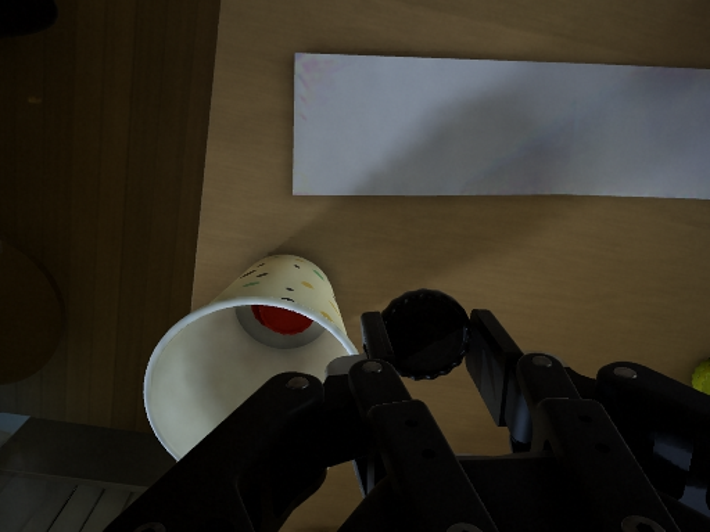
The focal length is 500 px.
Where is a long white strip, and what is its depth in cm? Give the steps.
Location: (343, 104)
Edges: (501, 195), (502, 61)
Size in pixels = sqrt((502 - 501)**2 + (195 - 61)**2) = 134 px
Physical size ~ 7.3 cm
Depth = focal length * physical size / size in pixels = 500 * 7.3 / 134 = 27.2 cm
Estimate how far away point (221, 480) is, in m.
0.087
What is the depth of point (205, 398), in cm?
24.5
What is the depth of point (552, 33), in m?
0.271
